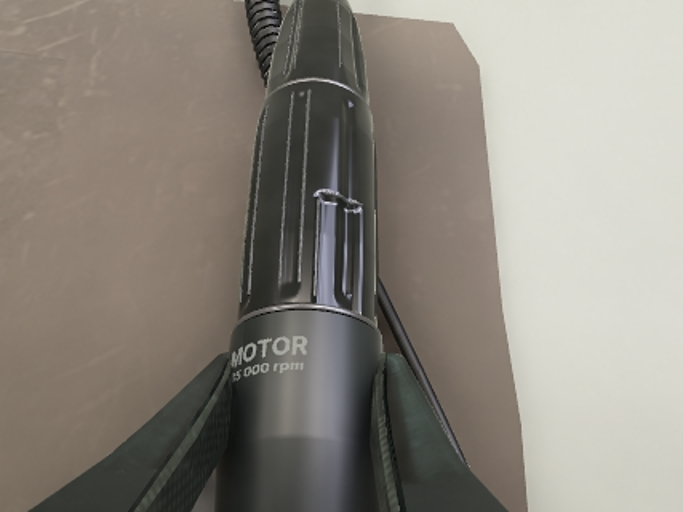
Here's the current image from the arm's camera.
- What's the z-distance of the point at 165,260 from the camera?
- 14.7cm
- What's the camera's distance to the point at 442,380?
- 13.2cm
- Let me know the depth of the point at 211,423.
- 8.4cm
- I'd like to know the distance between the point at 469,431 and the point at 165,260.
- 8.0cm
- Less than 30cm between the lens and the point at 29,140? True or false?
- True
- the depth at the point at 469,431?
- 12.7cm
